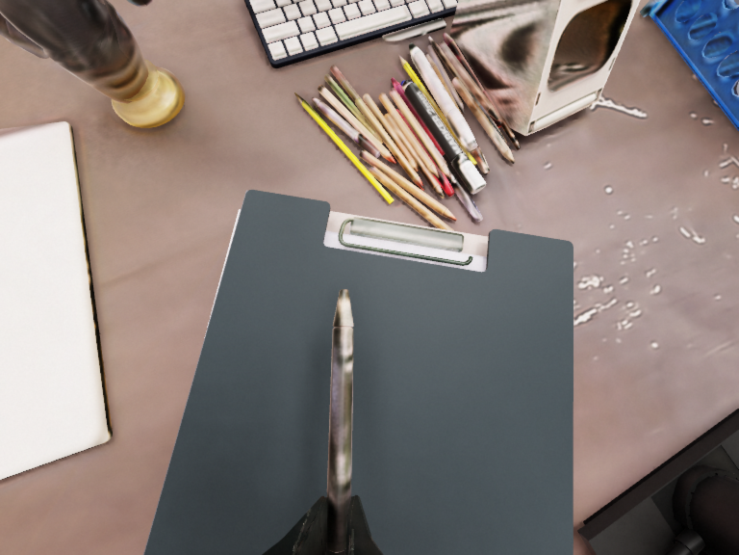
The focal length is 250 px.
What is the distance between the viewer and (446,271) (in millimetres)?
174

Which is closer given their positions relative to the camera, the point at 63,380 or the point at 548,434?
the point at 548,434

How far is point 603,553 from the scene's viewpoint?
19.8 centimetres

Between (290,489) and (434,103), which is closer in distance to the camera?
(290,489)

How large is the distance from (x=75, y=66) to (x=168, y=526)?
357 mm

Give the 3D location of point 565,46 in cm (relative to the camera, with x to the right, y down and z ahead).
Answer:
(22.0, -25.9, 28.6)

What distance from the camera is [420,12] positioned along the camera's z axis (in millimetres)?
311

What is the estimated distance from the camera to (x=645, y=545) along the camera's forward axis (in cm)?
20.0

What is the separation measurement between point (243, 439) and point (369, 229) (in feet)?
0.503

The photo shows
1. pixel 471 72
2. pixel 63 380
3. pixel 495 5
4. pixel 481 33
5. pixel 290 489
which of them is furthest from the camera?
pixel 471 72

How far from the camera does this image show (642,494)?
0.211 metres

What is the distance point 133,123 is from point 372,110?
0.260m

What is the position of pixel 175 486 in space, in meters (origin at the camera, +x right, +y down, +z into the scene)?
(-0.111, 0.119, 0.145)

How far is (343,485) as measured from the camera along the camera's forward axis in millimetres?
98

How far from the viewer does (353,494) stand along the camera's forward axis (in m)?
0.147

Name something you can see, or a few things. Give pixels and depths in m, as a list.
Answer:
- white marker (448, 104): 0.277 m
- green pencil (359, 117): 0.282 m
- black marker (469, 174): 0.258 m
- thin dark pen (439, 53): 0.306 m

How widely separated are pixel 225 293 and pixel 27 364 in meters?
0.227

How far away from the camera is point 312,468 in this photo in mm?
149
